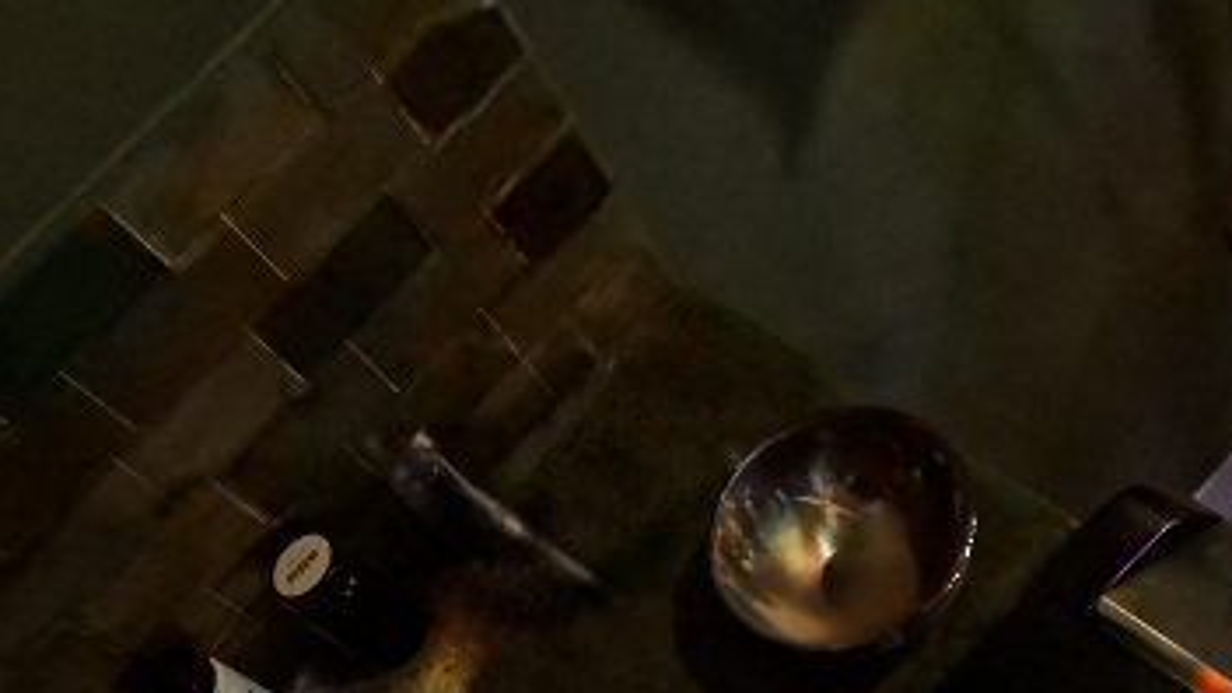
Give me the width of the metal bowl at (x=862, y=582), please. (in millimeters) around 121 millimetres
